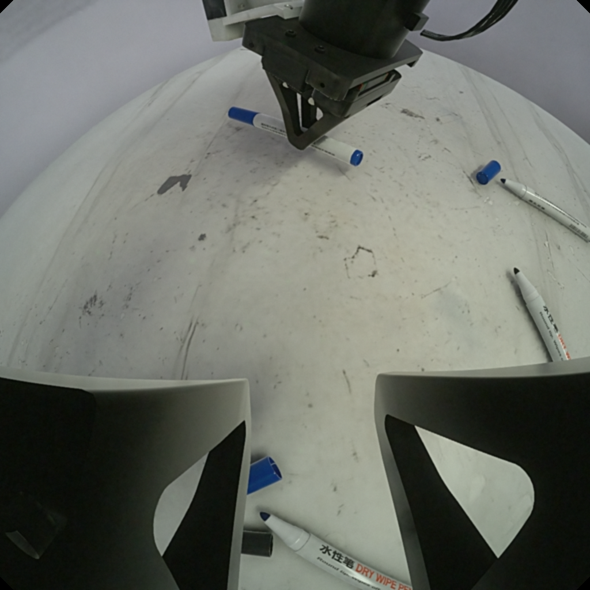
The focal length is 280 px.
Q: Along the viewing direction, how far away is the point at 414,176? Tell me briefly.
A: Maybe 20.3cm.
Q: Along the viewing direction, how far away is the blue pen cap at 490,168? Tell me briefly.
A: Maybe 19.0cm.
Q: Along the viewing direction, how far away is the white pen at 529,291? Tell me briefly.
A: Maybe 14.4cm.
